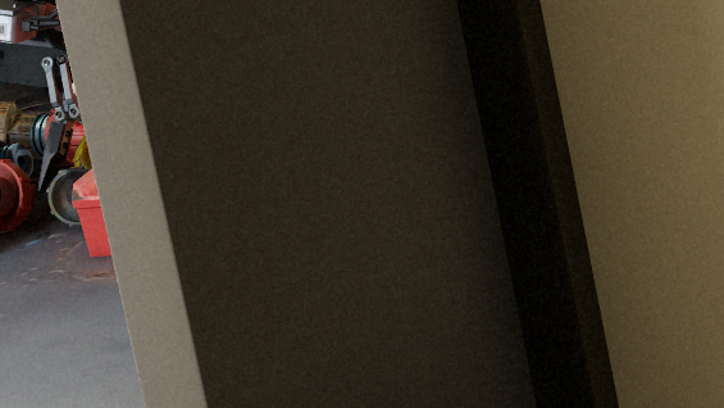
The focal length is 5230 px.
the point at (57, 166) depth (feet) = 14
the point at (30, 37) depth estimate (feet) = 14
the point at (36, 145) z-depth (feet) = 15
